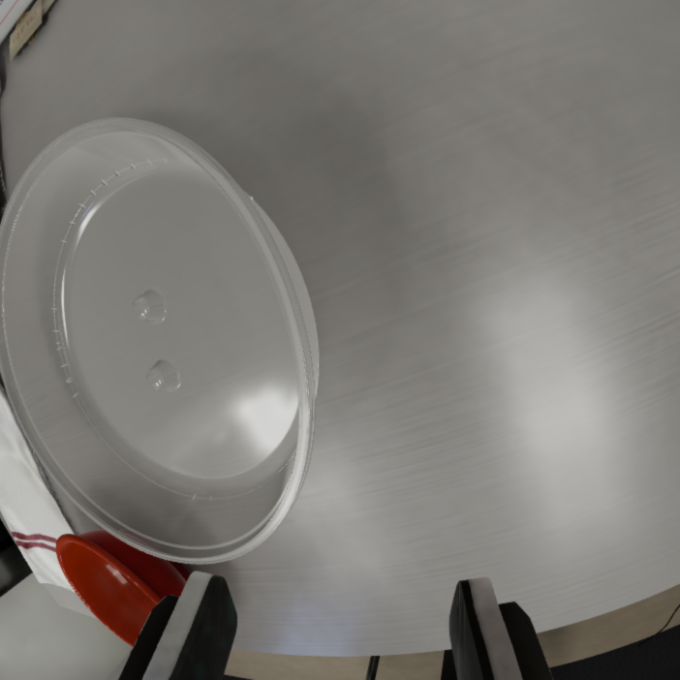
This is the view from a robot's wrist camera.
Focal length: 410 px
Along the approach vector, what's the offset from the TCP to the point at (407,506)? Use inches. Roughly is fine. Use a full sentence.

Counting only the direction the gripper points, the point at (407,506) is ahead of the jaw tips by 5 in.

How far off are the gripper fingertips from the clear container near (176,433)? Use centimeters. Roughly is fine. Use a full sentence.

The gap from the gripper tips to the clear container near (176,433) is around 21 cm.

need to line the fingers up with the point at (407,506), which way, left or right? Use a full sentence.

Compared with the jaws, the point at (407,506) is off to the right.

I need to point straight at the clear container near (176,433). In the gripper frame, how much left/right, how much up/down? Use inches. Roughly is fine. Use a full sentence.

The in-plane displacement from the gripper axis to the clear container near (176,433) amounts to 5 in left and 2 in down.

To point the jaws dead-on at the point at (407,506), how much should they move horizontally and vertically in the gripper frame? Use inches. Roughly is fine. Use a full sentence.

The alignment correction needed for the point at (407,506) in the gripper frame is 1 in right and 3 in down.

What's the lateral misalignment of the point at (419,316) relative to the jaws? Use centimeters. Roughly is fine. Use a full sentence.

The left/right gap between the gripper fingers and the point at (419,316) measures 3 cm right.

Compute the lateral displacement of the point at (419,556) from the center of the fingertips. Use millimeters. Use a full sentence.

The side offset from the fingertips to the point at (419,556) works out to 40 mm right.

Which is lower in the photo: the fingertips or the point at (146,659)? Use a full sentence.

The point at (146,659) is lower in the photo.

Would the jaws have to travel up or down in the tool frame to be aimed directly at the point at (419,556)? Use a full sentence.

In gripper coordinates, the vertical direction toward the point at (419,556) is down.

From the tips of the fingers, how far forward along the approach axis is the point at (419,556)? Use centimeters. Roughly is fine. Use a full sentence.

Measured along the approach axis, the fingertips are short of the point at (419,556) by 13 cm.

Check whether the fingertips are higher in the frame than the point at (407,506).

No.

